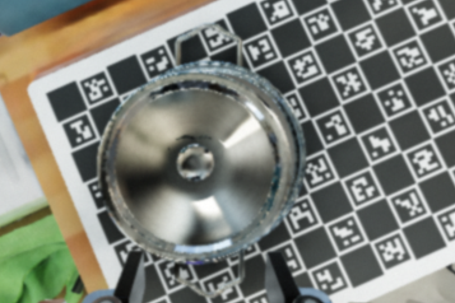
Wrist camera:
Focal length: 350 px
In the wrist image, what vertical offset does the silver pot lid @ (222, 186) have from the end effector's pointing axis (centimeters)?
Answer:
4.0 up
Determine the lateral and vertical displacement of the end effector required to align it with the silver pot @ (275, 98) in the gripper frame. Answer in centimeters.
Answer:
3.7 right and 8.2 up
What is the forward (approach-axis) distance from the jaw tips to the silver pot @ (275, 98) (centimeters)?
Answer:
2.8
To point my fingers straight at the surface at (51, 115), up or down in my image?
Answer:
up
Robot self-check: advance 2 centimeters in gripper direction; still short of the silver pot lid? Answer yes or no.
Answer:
No.
